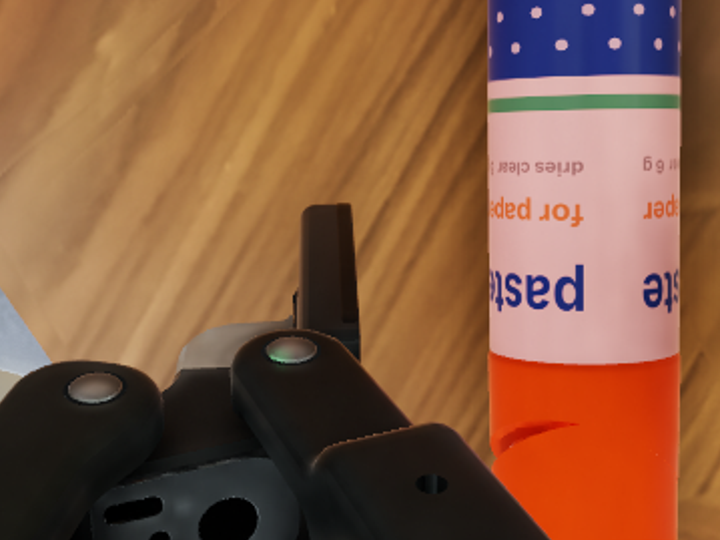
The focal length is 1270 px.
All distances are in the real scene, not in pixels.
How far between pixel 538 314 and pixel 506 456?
0.02 m

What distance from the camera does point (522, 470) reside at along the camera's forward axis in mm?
181

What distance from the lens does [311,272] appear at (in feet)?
0.48

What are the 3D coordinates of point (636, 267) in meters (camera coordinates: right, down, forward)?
(0.038, 0.000, 0.175)

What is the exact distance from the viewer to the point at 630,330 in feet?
0.57

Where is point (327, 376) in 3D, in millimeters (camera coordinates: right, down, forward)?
(-3, 10, 118)

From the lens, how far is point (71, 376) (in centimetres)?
12.0

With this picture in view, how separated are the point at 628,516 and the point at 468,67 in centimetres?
7.2

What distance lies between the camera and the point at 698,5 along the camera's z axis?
19.8cm

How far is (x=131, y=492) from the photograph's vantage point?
0.381 ft

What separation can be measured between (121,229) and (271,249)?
0.02 metres

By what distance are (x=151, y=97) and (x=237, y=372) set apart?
0.296 feet

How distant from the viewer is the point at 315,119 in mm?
200

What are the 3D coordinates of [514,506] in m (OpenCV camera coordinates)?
(0.011, 0.017, 0.094)

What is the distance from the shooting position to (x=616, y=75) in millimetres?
171

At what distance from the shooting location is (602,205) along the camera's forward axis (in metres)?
0.17

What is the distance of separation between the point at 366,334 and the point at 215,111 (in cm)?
4.3
